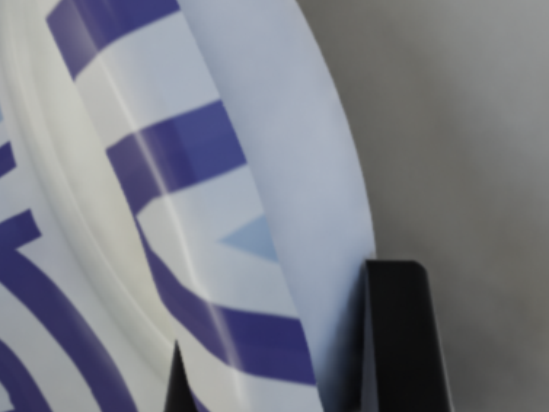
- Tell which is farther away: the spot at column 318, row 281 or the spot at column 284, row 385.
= spot at column 318, row 281
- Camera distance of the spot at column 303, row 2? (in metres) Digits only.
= 0.122
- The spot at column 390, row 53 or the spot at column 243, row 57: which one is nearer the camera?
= spot at column 243, row 57
